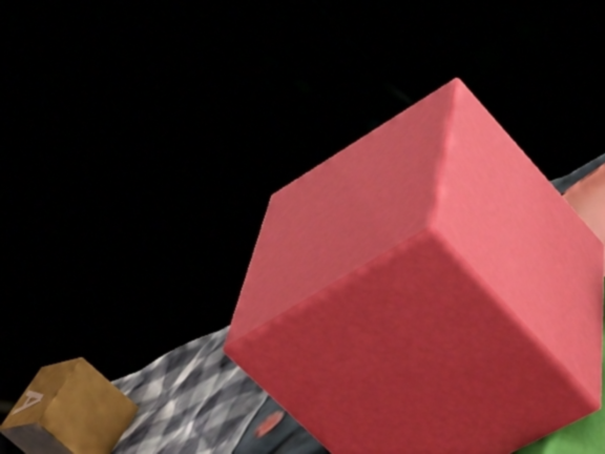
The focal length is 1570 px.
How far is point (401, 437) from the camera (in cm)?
29.3
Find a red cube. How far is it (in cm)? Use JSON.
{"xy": [426, 211], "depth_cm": 26.9}
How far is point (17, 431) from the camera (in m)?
0.56
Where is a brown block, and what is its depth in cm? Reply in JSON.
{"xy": [49, 420], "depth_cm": 55.3}
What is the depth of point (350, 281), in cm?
27.2
